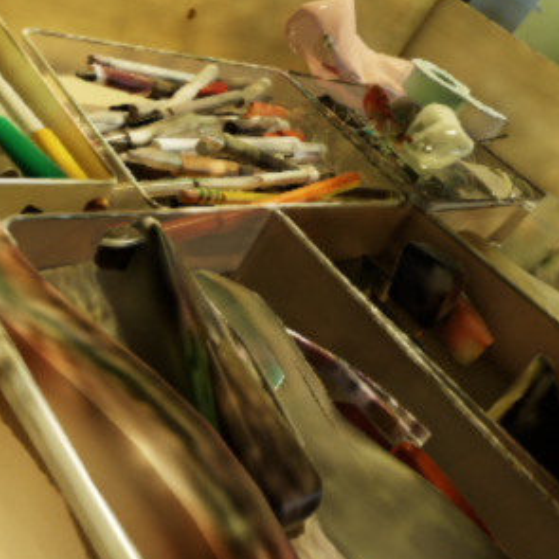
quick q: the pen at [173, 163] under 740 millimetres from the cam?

yes

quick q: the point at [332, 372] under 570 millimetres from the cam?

yes

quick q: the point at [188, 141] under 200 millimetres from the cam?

no

